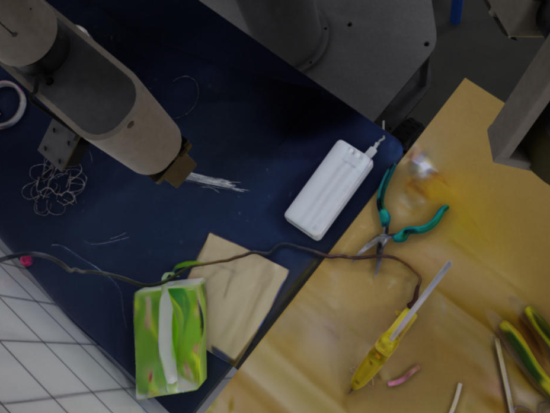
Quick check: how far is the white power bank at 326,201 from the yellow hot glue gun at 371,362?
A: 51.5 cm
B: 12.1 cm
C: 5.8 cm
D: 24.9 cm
D: 24.9 cm

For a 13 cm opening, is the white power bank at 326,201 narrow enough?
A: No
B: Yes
B: Yes

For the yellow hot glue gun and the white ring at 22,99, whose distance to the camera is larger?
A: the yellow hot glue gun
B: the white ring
B: the white ring

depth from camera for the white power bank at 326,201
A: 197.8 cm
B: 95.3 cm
B: 95.3 cm

